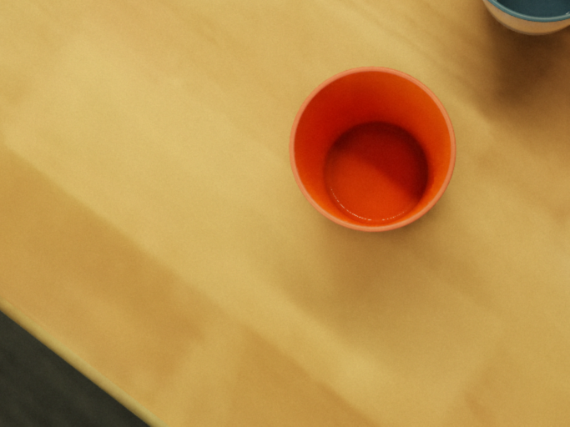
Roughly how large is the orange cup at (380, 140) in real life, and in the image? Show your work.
True size ≈ 7.7 cm
Endpoints: (313, 207), (431, 90)
Apparent size = √((431 - 313)² + (207 - 90)²) = 166 px
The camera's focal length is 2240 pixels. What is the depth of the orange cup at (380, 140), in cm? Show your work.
Depth = focal length · true size / apparent size = 2240 · 7.7 / 166 = 103.9 cm
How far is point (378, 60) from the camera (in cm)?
112.8
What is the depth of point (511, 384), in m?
1.096
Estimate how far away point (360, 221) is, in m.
1.110
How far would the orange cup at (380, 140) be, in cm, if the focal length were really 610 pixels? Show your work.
Depth = focal length · true size / apparent size = 610 · 7.7 / 166 = 28.3 cm
